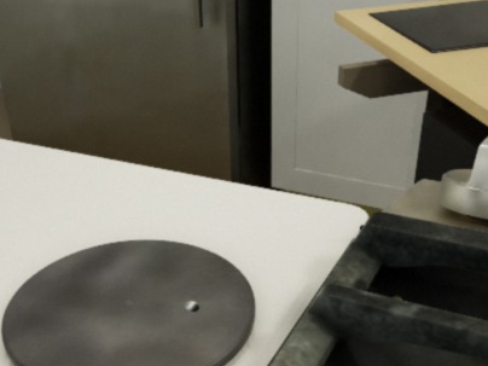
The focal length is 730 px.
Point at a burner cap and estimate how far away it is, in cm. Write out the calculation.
Location: (88, 331)
Opposite edges: (2, 341), (254, 299)
Size in the image = sqrt((254 - 2)**2 + (341 - 299)**2) = 255 px
Real size ~ 10.8 cm
Distance from the camera = focal length * real size / size in the image = 730 * 10.8 / 255 = 30.9 cm
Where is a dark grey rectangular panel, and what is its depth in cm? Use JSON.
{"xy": [486, 24], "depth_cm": 126.0}
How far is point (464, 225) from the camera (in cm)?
37.1
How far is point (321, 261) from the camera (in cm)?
35.2
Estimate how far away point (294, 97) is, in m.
1.920
